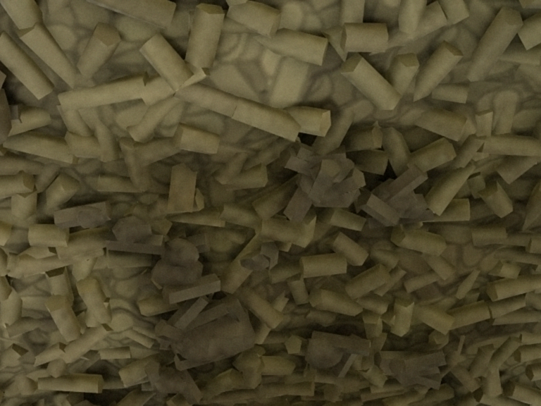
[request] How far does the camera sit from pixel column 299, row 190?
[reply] ~3.1 inches
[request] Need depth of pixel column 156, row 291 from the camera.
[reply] ~3.6 inches
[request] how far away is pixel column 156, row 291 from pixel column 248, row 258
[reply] ~0.5 inches
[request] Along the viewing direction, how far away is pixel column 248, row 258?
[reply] ~3.4 inches
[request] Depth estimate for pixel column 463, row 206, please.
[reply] ~3.4 inches
